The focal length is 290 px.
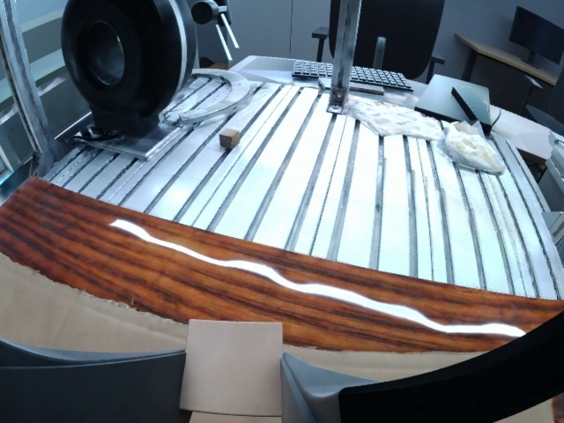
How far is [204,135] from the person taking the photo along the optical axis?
409 millimetres

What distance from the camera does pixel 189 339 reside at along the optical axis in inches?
3.11

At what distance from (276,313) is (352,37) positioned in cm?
41.4

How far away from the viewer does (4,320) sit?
0.569ft

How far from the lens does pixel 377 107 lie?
496 mm

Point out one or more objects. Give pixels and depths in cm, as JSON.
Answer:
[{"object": "crumpled white sheet", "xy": [430, 129], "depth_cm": 44.7}, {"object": "small flat rectangular block", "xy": [374, 88], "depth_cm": 58.4}, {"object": "crumpled white mound", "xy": [462, 143], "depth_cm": 39.4}, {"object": "black angular slab", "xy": [474, 105], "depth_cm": 49.3}]

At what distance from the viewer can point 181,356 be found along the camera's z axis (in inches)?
2.85

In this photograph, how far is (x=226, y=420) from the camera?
152 mm

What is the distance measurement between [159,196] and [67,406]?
12.78 inches

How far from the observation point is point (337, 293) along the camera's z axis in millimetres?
235

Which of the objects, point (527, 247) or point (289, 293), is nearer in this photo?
point (289, 293)

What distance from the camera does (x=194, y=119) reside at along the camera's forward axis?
426 mm

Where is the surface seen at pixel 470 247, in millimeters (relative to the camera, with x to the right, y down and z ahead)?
(205, 39, 273)

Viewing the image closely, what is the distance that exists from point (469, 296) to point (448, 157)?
0.798 feet

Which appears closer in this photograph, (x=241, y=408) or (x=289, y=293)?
(x=241, y=408)

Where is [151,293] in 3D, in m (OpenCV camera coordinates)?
(-0.112, 0.070, 0.226)

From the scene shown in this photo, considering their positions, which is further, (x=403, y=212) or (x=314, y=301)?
(x=403, y=212)

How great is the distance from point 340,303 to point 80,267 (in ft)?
0.81
